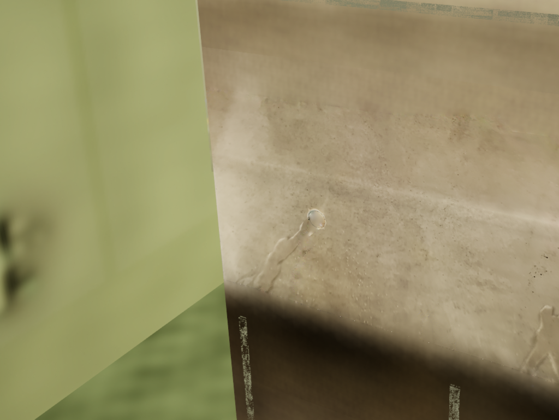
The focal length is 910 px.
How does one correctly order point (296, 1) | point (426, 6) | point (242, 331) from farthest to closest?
point (242, 331) → point (296, 1) → point (426, 6)

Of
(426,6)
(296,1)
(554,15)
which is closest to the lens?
(554,15)

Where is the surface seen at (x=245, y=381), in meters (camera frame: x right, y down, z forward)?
(-0.081, 0.409, 2.172)

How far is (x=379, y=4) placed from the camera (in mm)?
1581

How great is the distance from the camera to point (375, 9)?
5.211ft

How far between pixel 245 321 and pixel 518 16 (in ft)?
3.173

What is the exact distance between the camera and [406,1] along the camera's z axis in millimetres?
1548

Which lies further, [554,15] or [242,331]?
[242,331]

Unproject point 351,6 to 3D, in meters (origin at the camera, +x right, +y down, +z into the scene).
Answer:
(0.128, -0.360, 1.613)

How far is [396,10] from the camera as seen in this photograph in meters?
1.567

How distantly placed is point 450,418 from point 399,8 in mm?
833

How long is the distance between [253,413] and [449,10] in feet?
3.691

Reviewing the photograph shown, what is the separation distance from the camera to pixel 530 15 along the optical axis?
143.6 centimetres

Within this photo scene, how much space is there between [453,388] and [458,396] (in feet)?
0.064

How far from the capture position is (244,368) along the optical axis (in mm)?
2154

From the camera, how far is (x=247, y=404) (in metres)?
2.200

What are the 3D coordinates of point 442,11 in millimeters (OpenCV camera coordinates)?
(271, -330, 1519)

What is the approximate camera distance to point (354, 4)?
5.275 ft

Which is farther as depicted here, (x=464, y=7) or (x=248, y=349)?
(x=248, y=349)

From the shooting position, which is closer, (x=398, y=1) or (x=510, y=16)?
(x=510, y=16)

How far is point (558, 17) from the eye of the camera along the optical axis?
1412 millimetres

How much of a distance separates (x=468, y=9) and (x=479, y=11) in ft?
0.066
